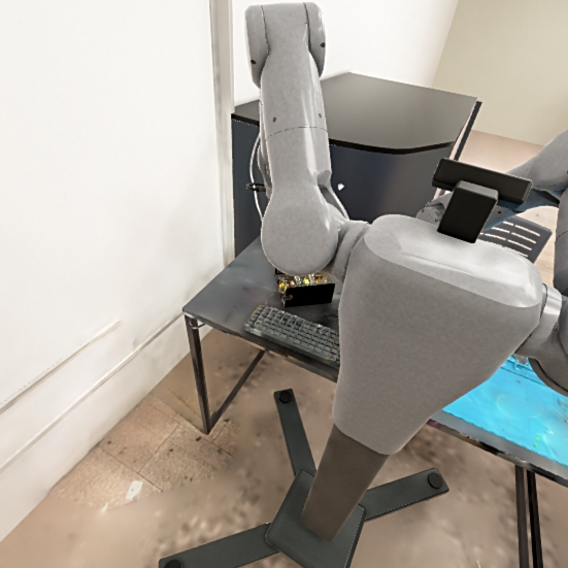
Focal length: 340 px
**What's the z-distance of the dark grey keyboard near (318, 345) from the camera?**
89.4 centimeters

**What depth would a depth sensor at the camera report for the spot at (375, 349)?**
46.9 centimeters

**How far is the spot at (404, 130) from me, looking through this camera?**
134.1 centimeters

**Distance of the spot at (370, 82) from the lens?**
206.5 centimeters

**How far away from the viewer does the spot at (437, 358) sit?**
42.0 centimeters

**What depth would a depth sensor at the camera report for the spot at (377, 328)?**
44.4 centimeters

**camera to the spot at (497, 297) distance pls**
35.0 centimeters

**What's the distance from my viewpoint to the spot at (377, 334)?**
45.1 centimeters

